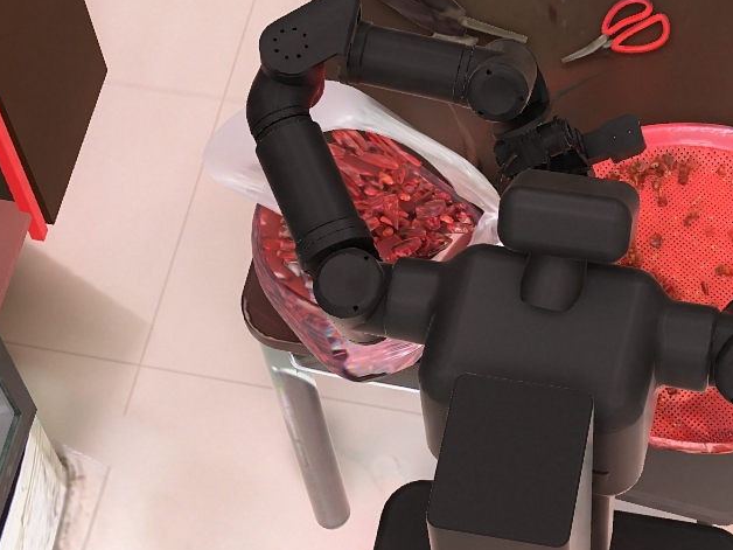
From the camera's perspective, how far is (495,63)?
2.491 meters

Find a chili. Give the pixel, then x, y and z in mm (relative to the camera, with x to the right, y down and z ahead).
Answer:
(423,210), at (78, -88, 2862)

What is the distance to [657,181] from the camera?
299.0cm

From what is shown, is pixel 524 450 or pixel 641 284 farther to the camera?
pixel 641 284

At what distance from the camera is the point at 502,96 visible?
8.194ft

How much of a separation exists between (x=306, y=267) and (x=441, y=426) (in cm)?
25.8

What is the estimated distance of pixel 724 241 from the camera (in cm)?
293.3

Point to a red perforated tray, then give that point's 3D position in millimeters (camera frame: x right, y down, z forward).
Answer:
(725, 141), at (513, -190, 2971)

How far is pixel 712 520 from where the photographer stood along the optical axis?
3.049 m

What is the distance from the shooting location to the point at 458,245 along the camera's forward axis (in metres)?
2.866

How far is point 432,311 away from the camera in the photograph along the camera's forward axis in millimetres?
2383

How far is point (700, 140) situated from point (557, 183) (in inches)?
28.48

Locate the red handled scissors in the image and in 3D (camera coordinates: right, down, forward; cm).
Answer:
[599,43], at (34.9, -34.7, 311.9)

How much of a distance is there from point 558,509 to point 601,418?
17.4 cm

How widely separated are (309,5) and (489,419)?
0.607 metres

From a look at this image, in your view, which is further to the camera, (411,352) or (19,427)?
(19,427)

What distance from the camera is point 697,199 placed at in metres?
2.973

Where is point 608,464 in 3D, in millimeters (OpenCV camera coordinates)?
(273, 213, 2341)

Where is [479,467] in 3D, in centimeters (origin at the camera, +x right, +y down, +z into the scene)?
(11.7, 20.1, 216.4)

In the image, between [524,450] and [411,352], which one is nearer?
[524,450]
